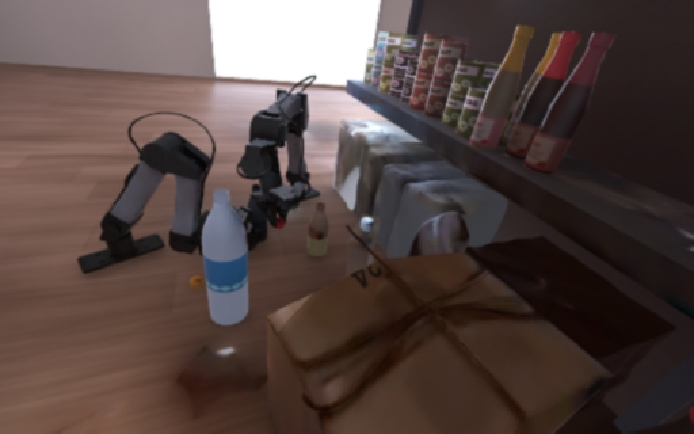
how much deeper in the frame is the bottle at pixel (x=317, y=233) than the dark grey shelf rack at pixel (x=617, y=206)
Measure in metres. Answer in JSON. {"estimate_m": 0.451}
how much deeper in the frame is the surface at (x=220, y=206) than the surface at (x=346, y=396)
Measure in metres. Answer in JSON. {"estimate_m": 0.251}
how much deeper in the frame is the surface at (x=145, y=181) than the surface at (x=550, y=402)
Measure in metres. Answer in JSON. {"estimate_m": 0.385}
